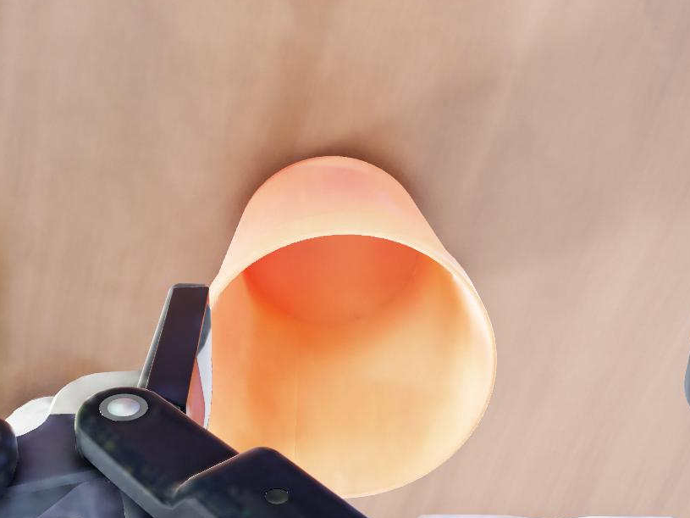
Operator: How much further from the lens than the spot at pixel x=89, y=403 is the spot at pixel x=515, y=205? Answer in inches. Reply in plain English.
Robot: 7.4 inches farther.
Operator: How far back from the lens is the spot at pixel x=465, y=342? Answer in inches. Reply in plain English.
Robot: It's roughly 9.8 inches from the lens.
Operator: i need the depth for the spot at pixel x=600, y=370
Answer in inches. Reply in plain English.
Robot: That's 12.9 inches.
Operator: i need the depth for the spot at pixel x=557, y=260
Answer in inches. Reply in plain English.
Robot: Roughly 12.2 inches from the viewpoint.
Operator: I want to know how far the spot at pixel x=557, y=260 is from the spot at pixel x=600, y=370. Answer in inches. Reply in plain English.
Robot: Roughly 1.9 inches.
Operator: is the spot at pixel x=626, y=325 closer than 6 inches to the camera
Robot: Nope
